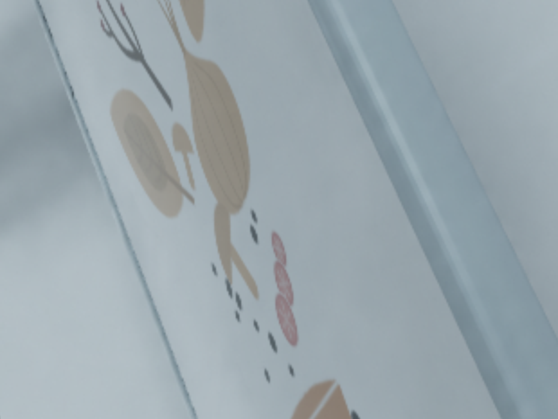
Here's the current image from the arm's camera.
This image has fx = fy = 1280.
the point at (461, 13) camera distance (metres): 0.45
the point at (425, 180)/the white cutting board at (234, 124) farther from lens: white cutting board at (234, 124)
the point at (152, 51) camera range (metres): 0.33
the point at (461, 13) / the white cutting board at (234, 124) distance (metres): 0.19
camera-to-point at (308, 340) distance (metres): 0.27
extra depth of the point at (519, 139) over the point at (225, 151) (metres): 0.13
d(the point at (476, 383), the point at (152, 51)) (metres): 0.16
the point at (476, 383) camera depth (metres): 0.20
